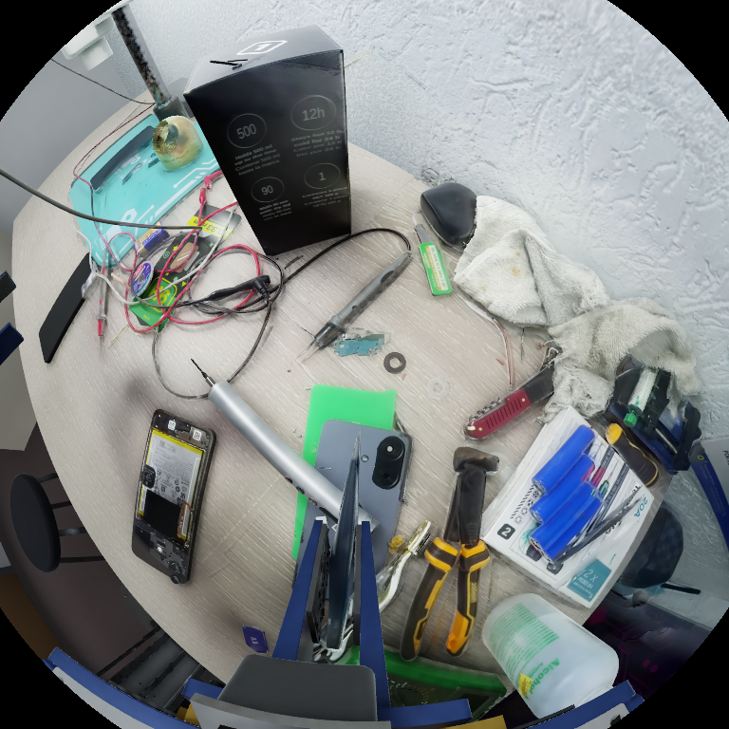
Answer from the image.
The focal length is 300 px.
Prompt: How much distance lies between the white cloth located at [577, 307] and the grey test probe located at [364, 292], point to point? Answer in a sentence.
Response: They're about 19.2cm apart.

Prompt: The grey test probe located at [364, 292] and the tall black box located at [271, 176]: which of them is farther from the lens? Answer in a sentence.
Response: The grey test probe is the more distant one.

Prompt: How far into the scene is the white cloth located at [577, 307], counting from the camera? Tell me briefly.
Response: 21.5cm from the camera.

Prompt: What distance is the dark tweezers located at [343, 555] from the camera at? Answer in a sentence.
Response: It's roughly 12.1cm from the lens.

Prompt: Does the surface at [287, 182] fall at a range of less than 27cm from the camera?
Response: Yep

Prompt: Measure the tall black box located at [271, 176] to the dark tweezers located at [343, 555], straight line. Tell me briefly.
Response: roughly 24.2cm

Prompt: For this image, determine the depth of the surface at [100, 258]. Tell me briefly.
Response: 27.2cm, roughly.

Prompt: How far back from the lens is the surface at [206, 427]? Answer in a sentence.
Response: It's about 23.5cm away.

